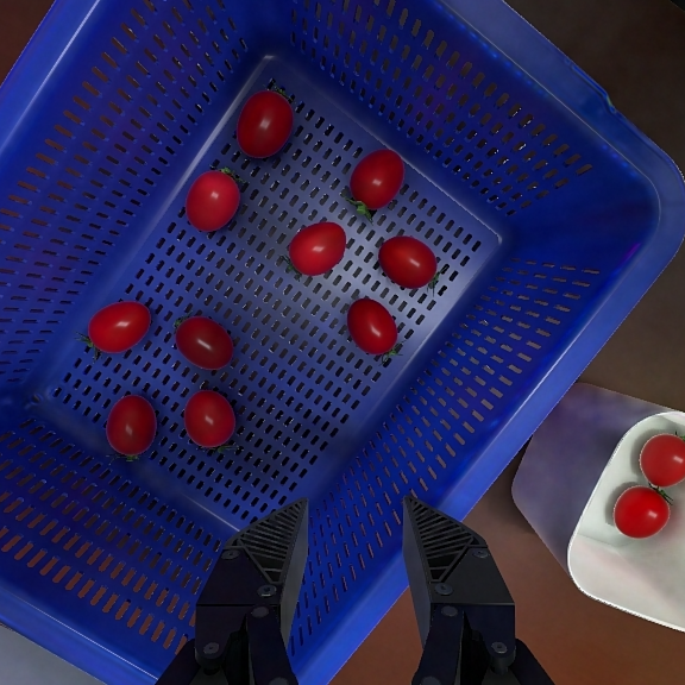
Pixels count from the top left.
[INFO] alignment offset from the tool axis to the red grape tomato @ (218,427) (meters; use signs: + is left and down): (0.084, -0.019)
[INFO] the blue basket @ (609,228) relative offset (hand frame) (meters; count left and down and forward as positive): (-0.123, -0.132, 0.034)
[INFO] the spot at (598,151) sideways correction (meters; use signs: + is left): -0.105
[INFO] horizontal and vertical gripper correction for the spot at (300,409) (meters; count left and down as positive): (0.037, -0.023)
[INFO] the red grape tomato @ (218,427) distance from lens (meters): 0.287
[INFO] depth reading for the spot at (300,409) (meters): 0.316
[INFO] tool tip to the spot at (598,151) along axis (meters): 0.013
